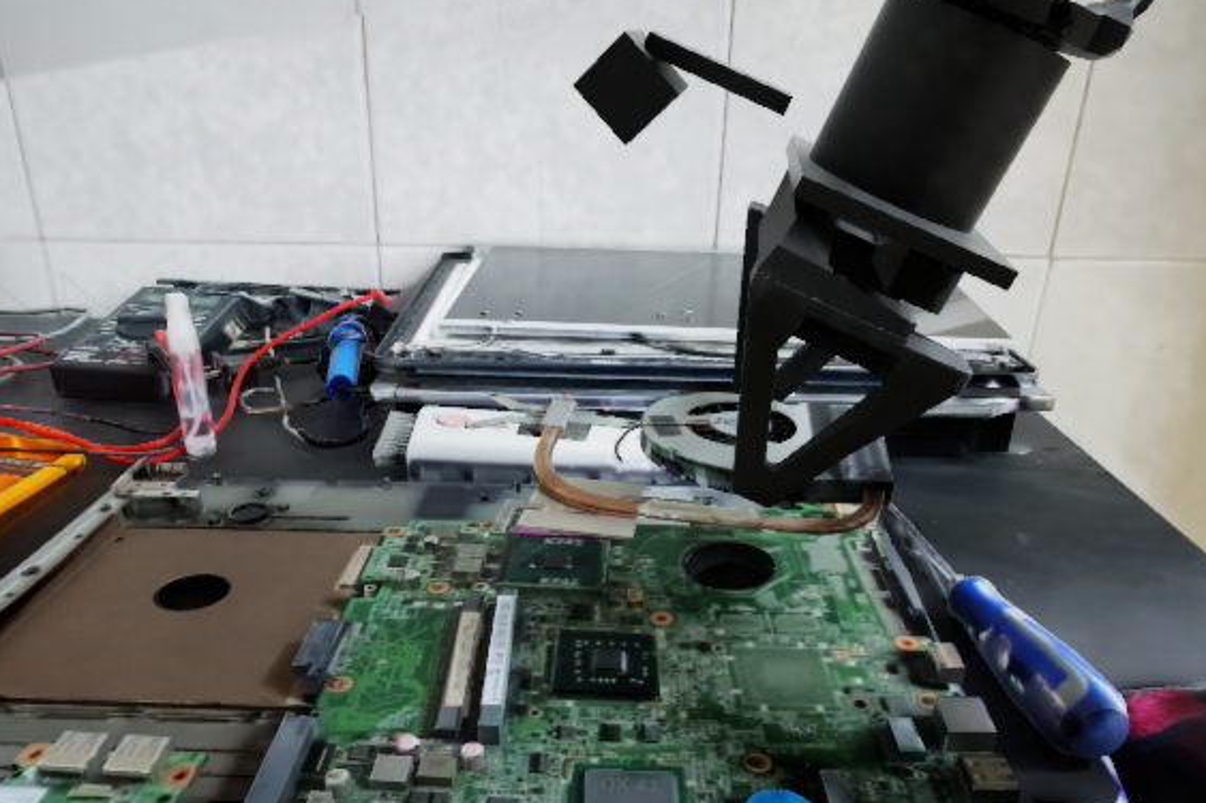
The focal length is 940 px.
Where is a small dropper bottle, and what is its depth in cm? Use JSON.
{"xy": [193, 442], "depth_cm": 47.6}
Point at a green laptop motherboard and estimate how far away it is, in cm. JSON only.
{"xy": [504, 756], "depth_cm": 26.6}
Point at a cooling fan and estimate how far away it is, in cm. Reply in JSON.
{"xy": [680, 429], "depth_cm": 34.0}
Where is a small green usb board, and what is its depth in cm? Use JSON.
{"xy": [146, 782], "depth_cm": 25.7}
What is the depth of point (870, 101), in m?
0.273
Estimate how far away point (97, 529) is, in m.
0.385
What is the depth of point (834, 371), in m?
0.474
